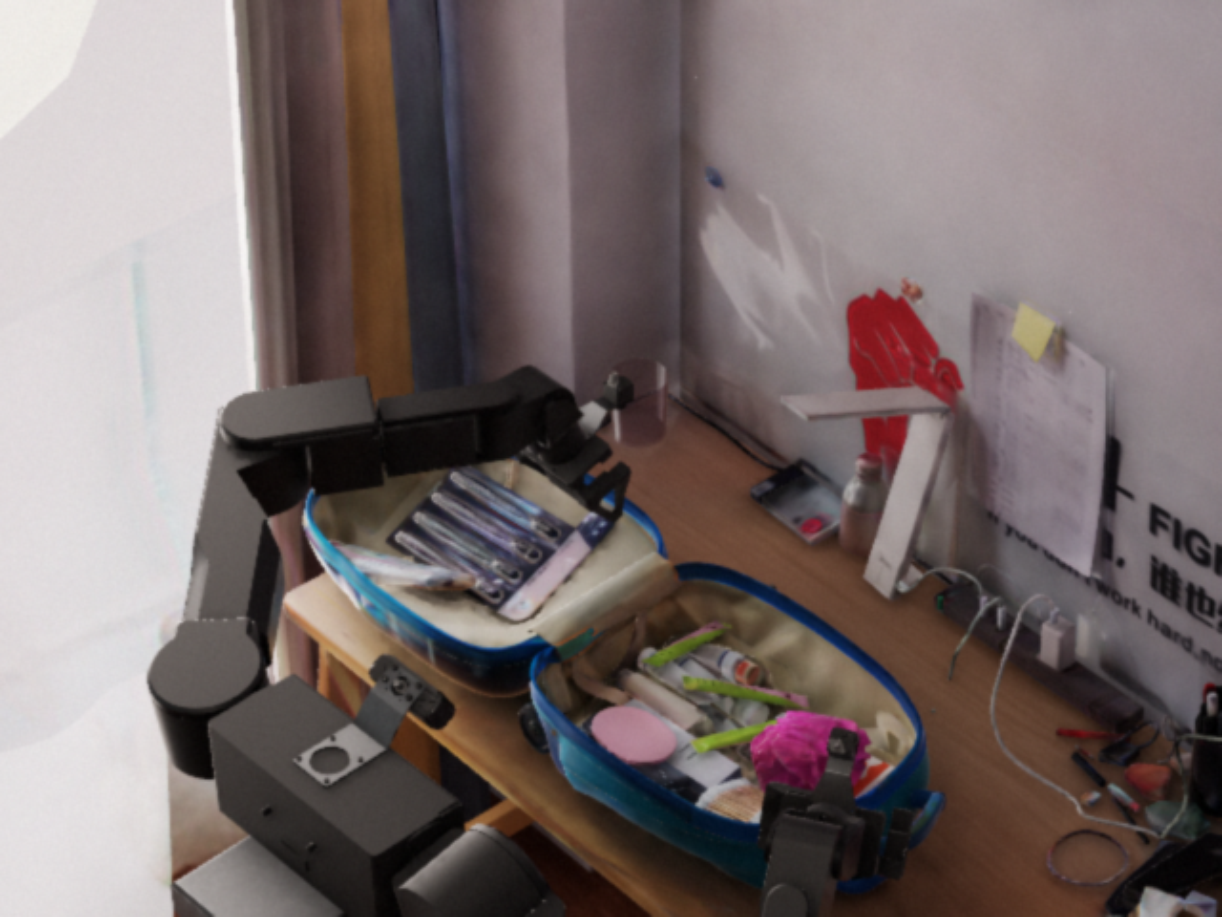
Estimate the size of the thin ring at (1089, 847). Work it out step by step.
Physical span ≈ 8.6 cm
Edge pixels: (1052, 847), (1128, 872)
Span in pixels = √((1128 - 1052)² + (872 - 847)²) = 80 px
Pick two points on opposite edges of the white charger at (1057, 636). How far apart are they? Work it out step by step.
Physical span ≈ 6.2 cm
Edge pixels: (1056, 670), (1059, 615)
Span in pixels = √((1059 - 1056)² + (670 - 615)²) = 55 px
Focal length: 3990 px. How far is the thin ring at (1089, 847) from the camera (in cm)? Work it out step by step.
Distance = focal length · physical span / span in pixels = 3990 · 8.6 / 80 = 428.9 cm
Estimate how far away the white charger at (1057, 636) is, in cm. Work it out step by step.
Distance = focal length · physical span / span in pixels = 3990 · 6.2 / 55 = 449.8 cm
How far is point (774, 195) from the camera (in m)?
4.582
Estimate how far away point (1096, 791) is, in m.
4.328
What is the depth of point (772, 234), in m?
4.619
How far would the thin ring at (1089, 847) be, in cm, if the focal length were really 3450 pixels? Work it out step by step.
Distance = focal length · physical span / span in pixels = 3450 · 8.6 / 80 = 370.9 cm
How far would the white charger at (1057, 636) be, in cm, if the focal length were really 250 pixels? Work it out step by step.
Distance = focal length · physical span / span in pixels = 250 · 6.2 / 55 = 28.2 cm
